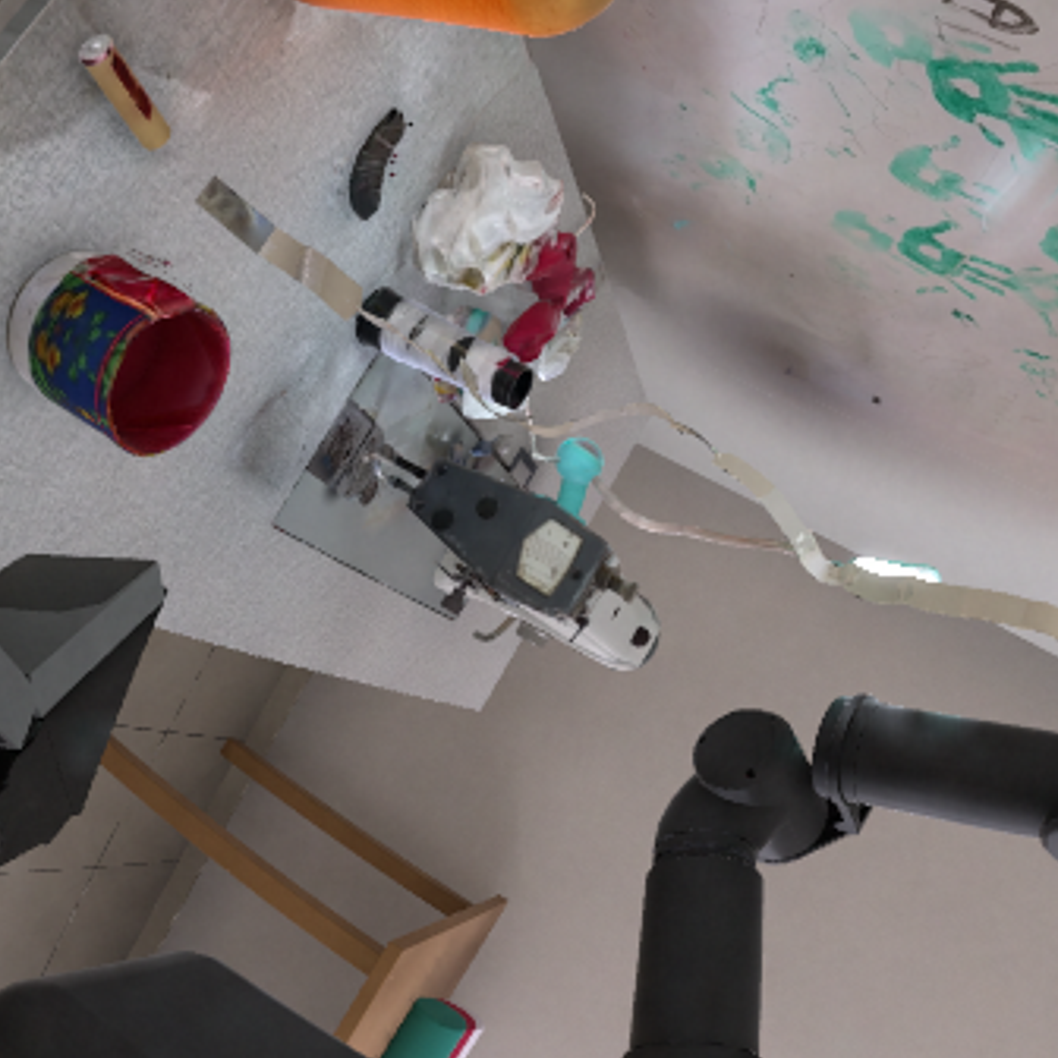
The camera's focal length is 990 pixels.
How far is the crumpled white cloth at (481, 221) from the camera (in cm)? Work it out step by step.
Actual size ~ 10.6 cm
Opposite edges: (448, 286), (514, 161)
Size in the image = sqrt((514 - 448)**2 + (286 - 161)**2) = 141 px
Depth = focal length * actual size / size in the image = 990 * 10.6 / 141 = 74.4 cm
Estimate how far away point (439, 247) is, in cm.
71.4
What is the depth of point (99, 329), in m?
0.408
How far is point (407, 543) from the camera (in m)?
0.968
